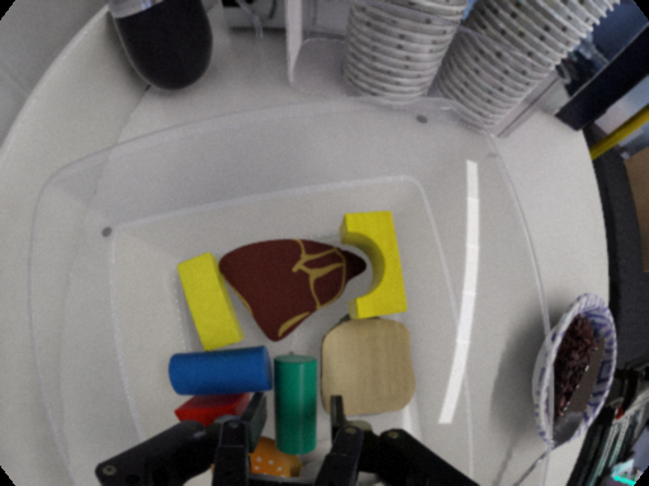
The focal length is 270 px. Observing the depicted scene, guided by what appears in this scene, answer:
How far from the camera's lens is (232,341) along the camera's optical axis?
0.154 meters

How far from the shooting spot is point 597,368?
5.37 inches

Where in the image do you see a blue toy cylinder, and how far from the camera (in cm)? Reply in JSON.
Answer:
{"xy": [238, 370], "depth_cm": 13.8}

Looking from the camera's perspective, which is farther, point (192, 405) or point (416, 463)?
point (192, 405)

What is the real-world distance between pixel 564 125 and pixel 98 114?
0.564 m

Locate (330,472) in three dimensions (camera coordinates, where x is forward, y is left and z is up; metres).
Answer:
(0.069, -0.002, -0.078)

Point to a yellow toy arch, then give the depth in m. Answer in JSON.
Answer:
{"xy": [366, 227], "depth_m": 0.162}

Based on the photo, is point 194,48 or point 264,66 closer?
point 194,48

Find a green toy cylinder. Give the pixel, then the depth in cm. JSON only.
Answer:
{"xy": [287, 415], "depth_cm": 13.6}

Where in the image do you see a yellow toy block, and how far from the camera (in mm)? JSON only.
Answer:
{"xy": [219, 308], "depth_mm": 158}

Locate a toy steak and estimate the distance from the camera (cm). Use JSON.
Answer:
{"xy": [299, 268], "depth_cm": 17.6}

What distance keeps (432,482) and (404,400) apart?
0.103 metres

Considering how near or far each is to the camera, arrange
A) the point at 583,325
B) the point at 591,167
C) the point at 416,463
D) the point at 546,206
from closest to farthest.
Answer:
the point at 416,463, the point at 583,325, the point at 546,206, the point at 591,167

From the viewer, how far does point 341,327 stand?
16.7 cm

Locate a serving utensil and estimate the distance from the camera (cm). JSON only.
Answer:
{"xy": [564, 422], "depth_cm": 13.0}

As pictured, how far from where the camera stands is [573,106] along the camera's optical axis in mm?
223

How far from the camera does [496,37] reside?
138 mm

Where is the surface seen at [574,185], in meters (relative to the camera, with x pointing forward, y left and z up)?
(0.233, -0.316, 0.073)

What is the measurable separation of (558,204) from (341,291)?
10.51 inches

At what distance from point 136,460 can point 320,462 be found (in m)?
0.130

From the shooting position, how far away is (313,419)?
0.142 m

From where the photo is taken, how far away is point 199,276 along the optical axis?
0.161m

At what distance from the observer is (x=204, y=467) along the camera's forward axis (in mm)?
87
